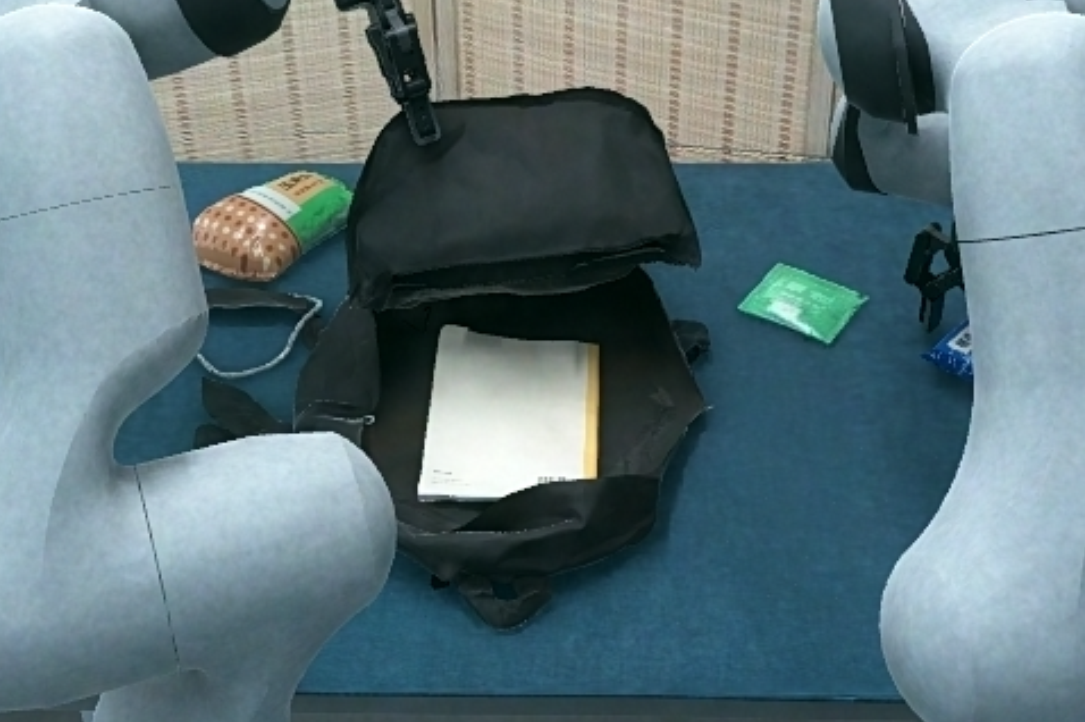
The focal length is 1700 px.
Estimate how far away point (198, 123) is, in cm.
200.3
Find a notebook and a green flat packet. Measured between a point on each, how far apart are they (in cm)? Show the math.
Notebook: pixel (516, 409), depth: about 147.9 cm
Green flat packet: pixel (834, 303), depth: about 160.4 cm
Gap in the image plane: about 31.2 cm
Depth gap = 160.4 - 147.9 = 12.5 cm
Straight-line distance = sqrt(gap in the image plane^2 + depth gap^2) = sqrt(31.2^2 + 12.5^2) = 33.6 cm
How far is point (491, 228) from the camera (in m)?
1.41
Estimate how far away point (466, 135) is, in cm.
143.4
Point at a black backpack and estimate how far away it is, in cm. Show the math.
Position in the image: (541, 255)
Edge pixels: (347, 234), (683, 435)
Size in pixels = sqrt((683 - 347)^2 + (435 - 234)^2) = 392 px
Real size: about 33.7 cm
Distance from the camera = focal length * real size / size in pixels = 1700 * 33.7 / 392 = 146.1 cm
